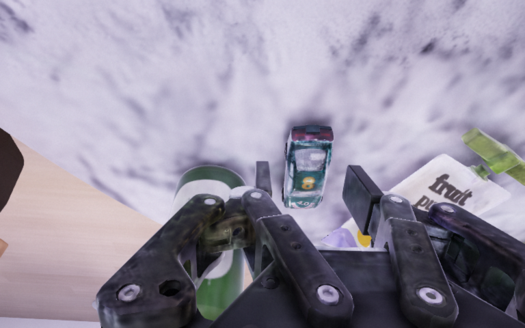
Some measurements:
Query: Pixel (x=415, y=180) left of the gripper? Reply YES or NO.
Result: NO
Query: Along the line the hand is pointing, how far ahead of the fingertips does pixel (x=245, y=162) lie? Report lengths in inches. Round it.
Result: 1 in
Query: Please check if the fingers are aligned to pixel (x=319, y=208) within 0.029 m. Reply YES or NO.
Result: NO
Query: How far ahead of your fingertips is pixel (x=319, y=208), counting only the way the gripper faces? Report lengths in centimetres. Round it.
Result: 4 cm
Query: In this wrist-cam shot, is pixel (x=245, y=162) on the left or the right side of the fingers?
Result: left
